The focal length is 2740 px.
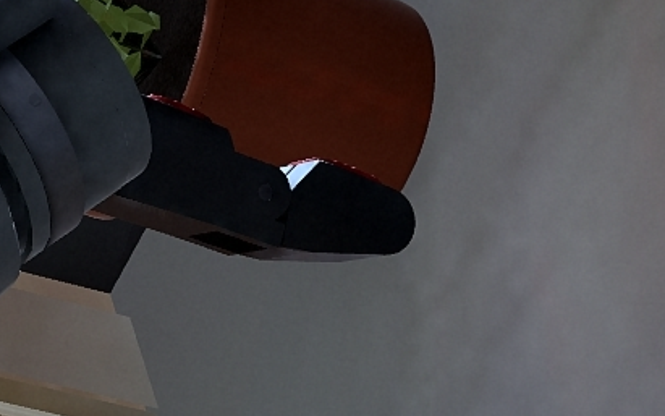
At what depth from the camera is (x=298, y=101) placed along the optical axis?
2316 mm

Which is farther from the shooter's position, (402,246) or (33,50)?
(402,246)

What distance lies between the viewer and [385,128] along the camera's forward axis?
7.776 feet

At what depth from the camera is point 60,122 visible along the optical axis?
80.2 centimetres

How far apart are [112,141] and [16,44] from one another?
41mm

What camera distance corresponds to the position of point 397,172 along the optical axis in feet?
7.85

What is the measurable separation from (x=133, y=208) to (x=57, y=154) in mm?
179

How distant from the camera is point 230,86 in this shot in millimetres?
2277

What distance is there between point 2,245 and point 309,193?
22.7 cm

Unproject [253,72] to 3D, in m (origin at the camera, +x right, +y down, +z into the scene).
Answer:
(-0.066, -0.113, 2.287)

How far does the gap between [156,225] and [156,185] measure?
0.04 metres

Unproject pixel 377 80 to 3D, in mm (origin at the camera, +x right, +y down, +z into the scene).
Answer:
(39, -110, 2362)

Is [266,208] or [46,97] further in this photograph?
[266,208]

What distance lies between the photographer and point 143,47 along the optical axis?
236.8 centimetres

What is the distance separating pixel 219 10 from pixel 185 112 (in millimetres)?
1284

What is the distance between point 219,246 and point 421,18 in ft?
4.74

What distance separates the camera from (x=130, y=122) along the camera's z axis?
0.82 metres

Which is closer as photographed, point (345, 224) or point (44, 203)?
point (44, 203)

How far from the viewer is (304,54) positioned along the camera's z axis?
7.603 ft

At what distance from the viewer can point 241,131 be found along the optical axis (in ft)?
7.54

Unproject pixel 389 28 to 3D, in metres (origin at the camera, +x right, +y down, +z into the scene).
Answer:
(0.049, -0.157, 2.392)
